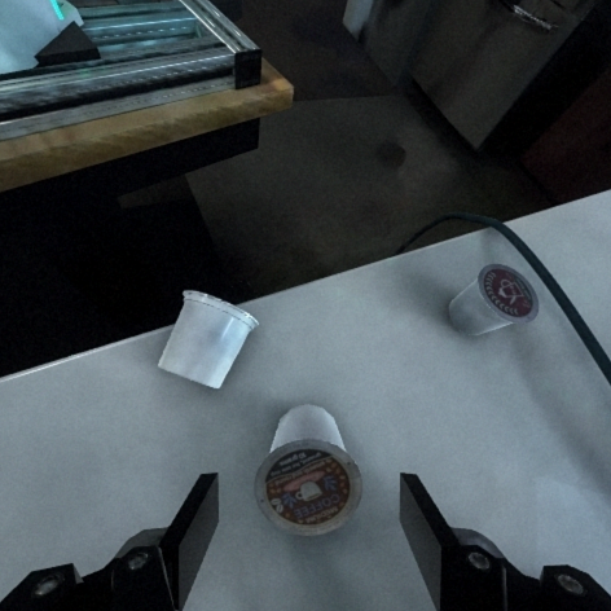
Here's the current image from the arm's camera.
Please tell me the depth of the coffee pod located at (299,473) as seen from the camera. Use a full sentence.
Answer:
From the lens, the coffee pod located at (299,473) is about 13.1 centimetres away.
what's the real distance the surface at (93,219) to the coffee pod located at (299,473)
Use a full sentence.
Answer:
Between the surface at (93,219) and the coffee pod located at (299,473), the distance is 44.8 centimetres.
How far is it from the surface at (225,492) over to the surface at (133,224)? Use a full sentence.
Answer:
The direct distance between the surface at (225,492) and the surface at (133,224) works out to 131.0 centimetres.
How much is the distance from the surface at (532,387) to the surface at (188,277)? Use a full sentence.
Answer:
From the surface at (532,387) to the surface at (188,277) it is 113.6 centimetres.
